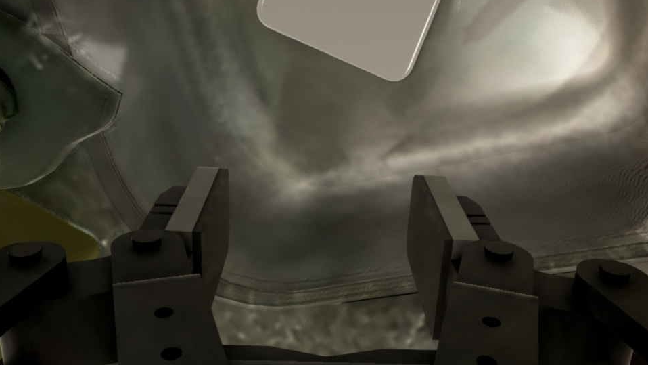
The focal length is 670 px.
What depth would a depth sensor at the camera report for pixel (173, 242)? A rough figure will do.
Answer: about 12 centimetres
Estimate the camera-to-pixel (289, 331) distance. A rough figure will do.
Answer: about 33 centimetres
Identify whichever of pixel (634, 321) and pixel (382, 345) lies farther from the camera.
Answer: pixel (382, 345)
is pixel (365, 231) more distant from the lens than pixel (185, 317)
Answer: yes
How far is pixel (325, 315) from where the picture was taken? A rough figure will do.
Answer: about 32 centimetres
